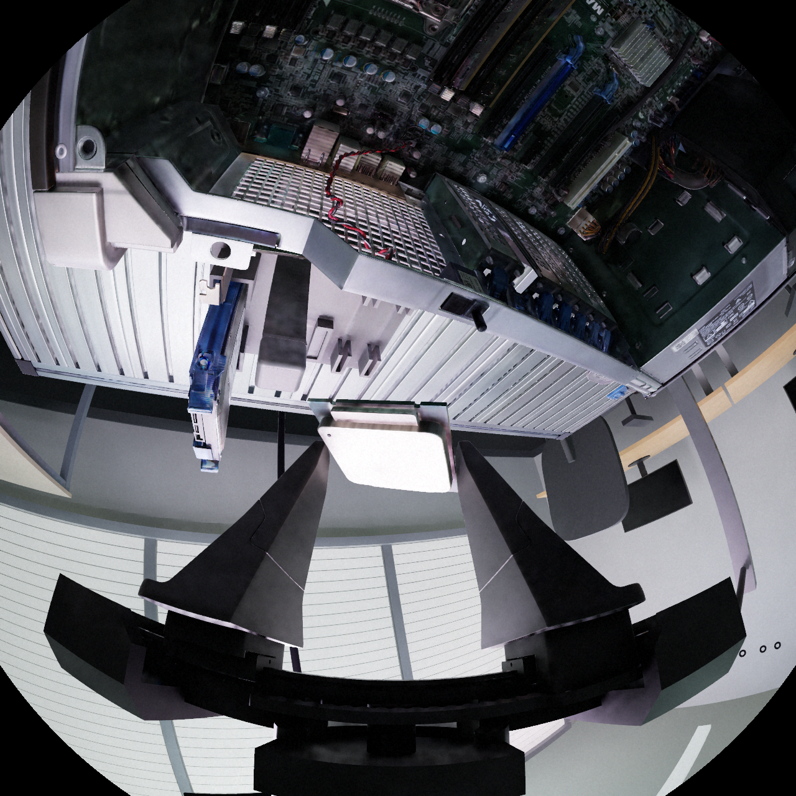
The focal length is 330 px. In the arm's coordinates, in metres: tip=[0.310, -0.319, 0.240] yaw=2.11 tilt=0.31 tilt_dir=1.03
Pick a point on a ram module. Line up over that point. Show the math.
Ram module: at (459, 78)
Where the gripper would land: (356, 196)
Gap right in the image ≈ 0.065 m
Gap up in the image ≈ 0.101 m
Image right, in the arm's axes = (cos(yaw), sin(yaw)) = (cos(2.11), sin(2.11)) = (-0.513, 0.858)
Image up, in the arm's axes = (-sin(yaw), cos(yaw)) = (-0.858, -0.513)
Move = gap right × image right + gap up × image up = 0.065 × (-0.513, 0.858) + 0.101 × (-0.858, -0.513) = (-0.120, 0.004) m
New position = tip + move = (0.310, -0.319) + (-0.120, 0.004) = (0.190, -0.315) m
Length of the move = √((-0.120)² + 0.004²) = 0.120 m
Lined up already (within 0.02 m)? 0.120 ≥ 0.02, so no
